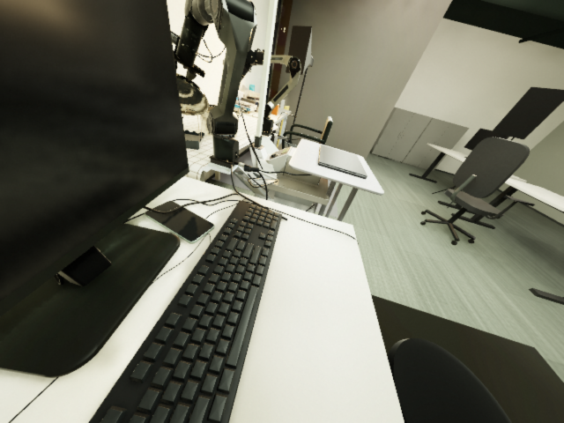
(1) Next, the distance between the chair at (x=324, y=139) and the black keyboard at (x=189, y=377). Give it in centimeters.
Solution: 191.6
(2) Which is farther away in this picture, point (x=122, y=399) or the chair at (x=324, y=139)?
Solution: chair at (x=324, y=139)
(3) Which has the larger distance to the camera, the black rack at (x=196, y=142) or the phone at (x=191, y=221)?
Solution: black rack
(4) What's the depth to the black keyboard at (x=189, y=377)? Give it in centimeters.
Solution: 20.8
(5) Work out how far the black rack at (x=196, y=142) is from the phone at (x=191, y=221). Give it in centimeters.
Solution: 48.7
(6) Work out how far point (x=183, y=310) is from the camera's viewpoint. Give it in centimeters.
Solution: 25.8
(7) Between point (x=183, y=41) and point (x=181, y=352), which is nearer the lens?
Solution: point (x=181, y=352)
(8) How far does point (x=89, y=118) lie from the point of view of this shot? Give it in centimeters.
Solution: 19.4
